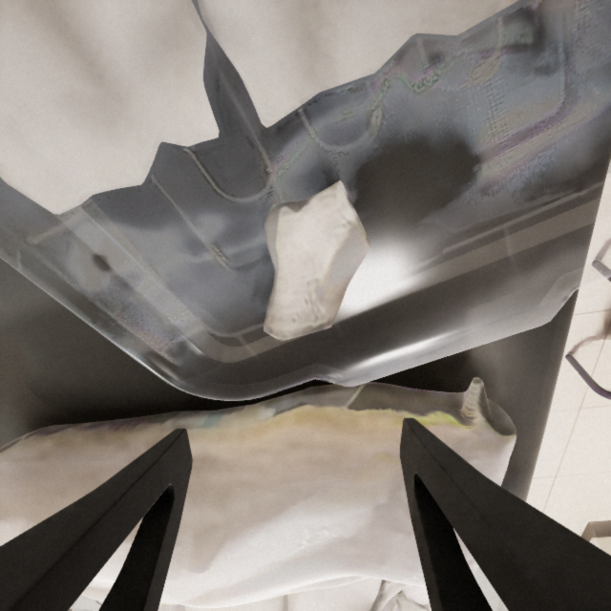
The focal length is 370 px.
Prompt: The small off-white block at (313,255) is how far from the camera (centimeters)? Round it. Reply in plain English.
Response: The camera is separated from the small off-white block at (313,255) by 16 cm.

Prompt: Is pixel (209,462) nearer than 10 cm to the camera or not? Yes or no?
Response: No.

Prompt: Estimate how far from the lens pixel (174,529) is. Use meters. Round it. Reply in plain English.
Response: The distance from the camera to pixel (174,529) is 0.10 m.

